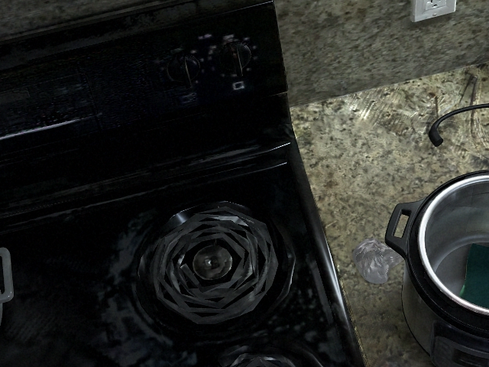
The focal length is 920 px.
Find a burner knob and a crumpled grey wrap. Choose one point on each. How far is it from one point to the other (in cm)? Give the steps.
Burner knob: pixel (189, 68), depth ≈ 123.8 cm
Crumpled grey wrap: pixel (380, 260), depth ≈ 134.1 cm
Gap across the image ≈ 38.2 cm
Depth gap = 134.1 - 123.8 = 10.3 cm
Straight-line distance = sqrt(gap across the image^2 + depth gap^2) = sqrt(38.2^2 + 10.3^2) = 39.6 cm
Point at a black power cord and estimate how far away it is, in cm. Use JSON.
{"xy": [432, 134], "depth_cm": 143.1}
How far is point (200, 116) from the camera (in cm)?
137.3
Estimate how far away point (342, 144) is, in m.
1.49
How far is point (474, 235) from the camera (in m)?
1.28
